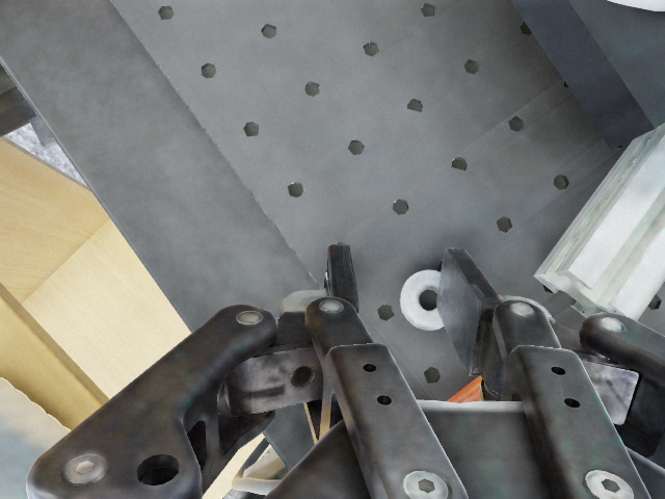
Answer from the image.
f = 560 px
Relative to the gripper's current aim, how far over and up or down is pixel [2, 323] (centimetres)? 16.8 centimetres to the left; 5.8 centimetres down
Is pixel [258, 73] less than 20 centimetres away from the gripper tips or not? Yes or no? Yes
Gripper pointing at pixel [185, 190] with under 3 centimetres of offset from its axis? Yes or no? No
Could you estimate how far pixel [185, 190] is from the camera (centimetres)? 19.9 centimetres
